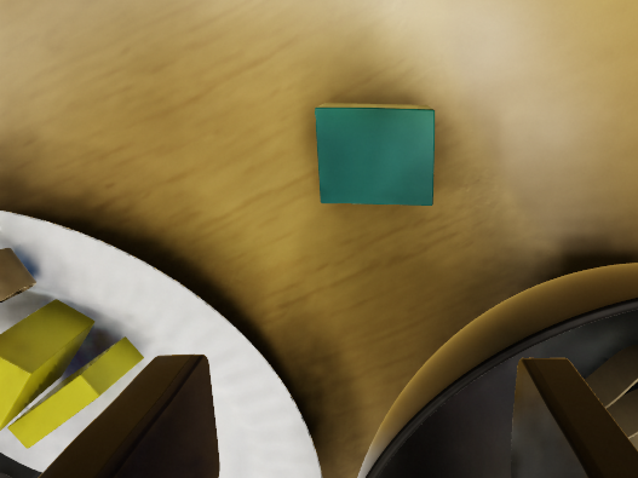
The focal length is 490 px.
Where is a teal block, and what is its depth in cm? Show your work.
Position in the image: (401, 153)
Edge pixels: (317, 154), (434, 154)
Size in the image = 434 - 317 = 117 px
Physical size: about 3.2 cm
Distance = focal length * physical size / size in the image = 490 * 3.2 / 117 = 13.4 cm
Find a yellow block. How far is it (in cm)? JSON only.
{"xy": [47, 328], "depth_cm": 15.3}
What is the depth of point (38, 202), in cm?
16.1
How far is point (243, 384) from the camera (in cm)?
16.3
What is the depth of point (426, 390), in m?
0.110
